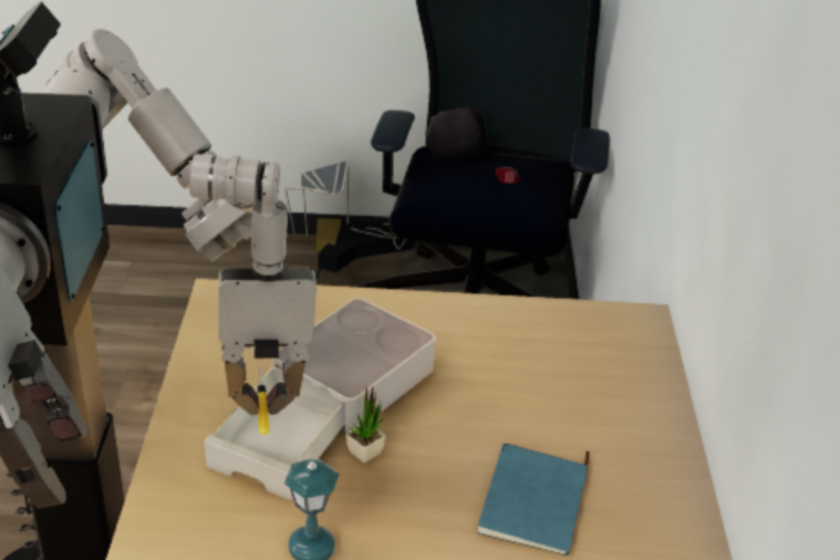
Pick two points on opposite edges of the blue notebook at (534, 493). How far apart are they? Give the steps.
True span ≈ 15.0 cm
Opposite edges: (491, 484), (579, 504)
Span in the image = √((579 - 491)² + (504 - 484)²) = 90 px
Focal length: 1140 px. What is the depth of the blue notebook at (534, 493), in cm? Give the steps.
Distance from the camera = focal length × true span / span in the image = 1140 × 15.0 / 90 = 190.0 cm
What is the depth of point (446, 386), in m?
2.195
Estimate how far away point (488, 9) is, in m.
3.303
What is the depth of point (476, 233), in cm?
319.8
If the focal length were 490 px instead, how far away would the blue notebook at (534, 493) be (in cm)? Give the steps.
Distance from the camera = focal length × true span / span in the image = 490 × 15.0 / 90 = 81.7 cm
